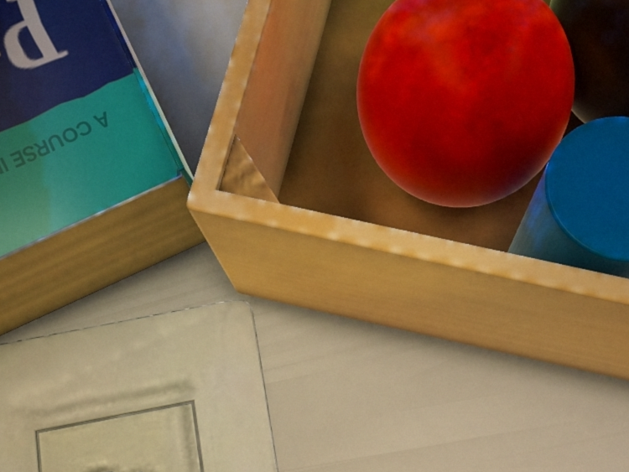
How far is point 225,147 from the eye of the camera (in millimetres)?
174

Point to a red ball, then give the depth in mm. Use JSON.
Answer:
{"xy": [455, 70], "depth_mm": 178}

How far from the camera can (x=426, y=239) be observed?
6.50 inches

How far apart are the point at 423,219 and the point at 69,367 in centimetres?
9.7

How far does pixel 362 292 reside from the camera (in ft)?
0.646

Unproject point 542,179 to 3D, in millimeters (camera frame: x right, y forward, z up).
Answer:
(44, 170, 11)

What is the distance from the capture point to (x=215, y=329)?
22.5 cm

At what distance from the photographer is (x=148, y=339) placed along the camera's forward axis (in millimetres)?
226

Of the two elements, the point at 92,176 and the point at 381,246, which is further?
the point at 92,176

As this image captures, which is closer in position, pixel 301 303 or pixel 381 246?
pixel 381 246

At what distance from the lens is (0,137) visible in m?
0.199

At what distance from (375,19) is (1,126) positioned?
0.105 m

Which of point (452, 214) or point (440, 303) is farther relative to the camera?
point (452, 214)

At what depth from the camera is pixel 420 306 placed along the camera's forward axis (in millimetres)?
196

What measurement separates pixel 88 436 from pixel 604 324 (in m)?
0.126

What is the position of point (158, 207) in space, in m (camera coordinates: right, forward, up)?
(-0.035, 0.203, 0.006)

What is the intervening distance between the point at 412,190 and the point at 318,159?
37 millimetres

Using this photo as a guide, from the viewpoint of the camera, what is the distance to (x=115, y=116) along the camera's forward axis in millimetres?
199
